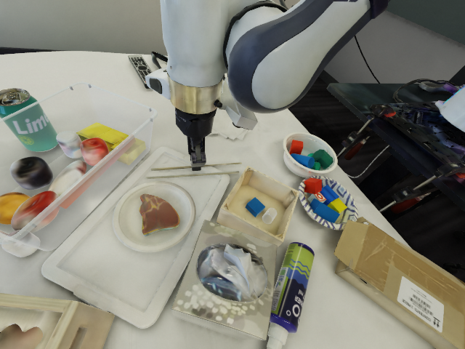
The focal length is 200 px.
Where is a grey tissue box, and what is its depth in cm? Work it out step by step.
Position in the image: (221, 299)
Opposite edges: (187, 267), (273, 297)
Apparent size = √((273 − 187)² + (297 − 267)²) = 91 px
Physical size ≈ 10.9 cm
Depth = focal length × physical size / apparent size = 200 × 10.9 / 91 = 24.0 cm
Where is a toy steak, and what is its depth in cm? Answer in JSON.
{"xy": [158, 219], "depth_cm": 38.5}
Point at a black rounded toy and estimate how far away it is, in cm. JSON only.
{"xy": [40, 170], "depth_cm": 37.4}
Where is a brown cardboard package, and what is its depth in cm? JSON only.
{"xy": [433, 297], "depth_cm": 36.5}
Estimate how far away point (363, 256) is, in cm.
38.9
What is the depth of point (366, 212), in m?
0.529
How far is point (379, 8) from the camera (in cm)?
18.7
